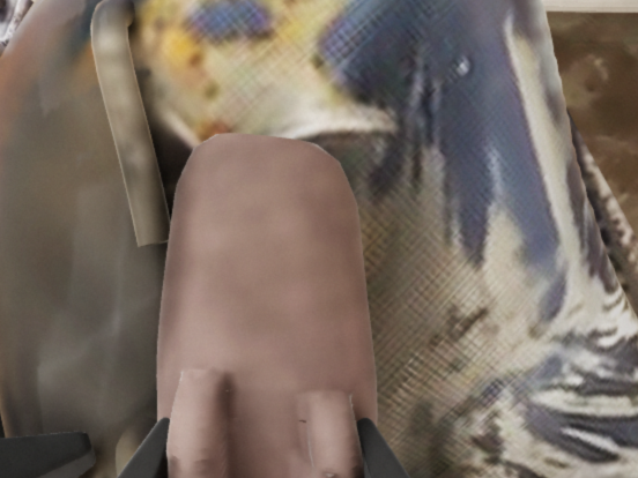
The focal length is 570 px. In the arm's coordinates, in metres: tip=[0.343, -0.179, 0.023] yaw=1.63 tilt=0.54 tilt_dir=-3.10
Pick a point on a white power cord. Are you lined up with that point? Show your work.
White power cord: pixel (621, 2)
Where the gripper would land: (266, 402)
Error right in the image ~ 0.164 m
Error up in the image ~ 0.146 m
Image right, in the arm's axes = (cos(yaw), sin(yaw)) = (cos(1.63), sin(1.63)) = (-0.059, 0.998)
Image up, in the arm's axes = (-sin(yaw), cos(yaw)) = (-0.998, -0.059)
Move = error right * image right + error up * image up = 0.164 * (-0.059, 0.998) + 0.146 * (-0.998, -0.059) = (-0.155, 0.155) m
Target = tip + move = (0.343, -0.179) + (-0.155, 0.155) = (0.188, -0.024) m
Distance to move = sqrt((-0.155)**2 + 0.155**2) = 0.219 m
Lined up (within 0.02 m)? 0.219 >= 0.02, so no
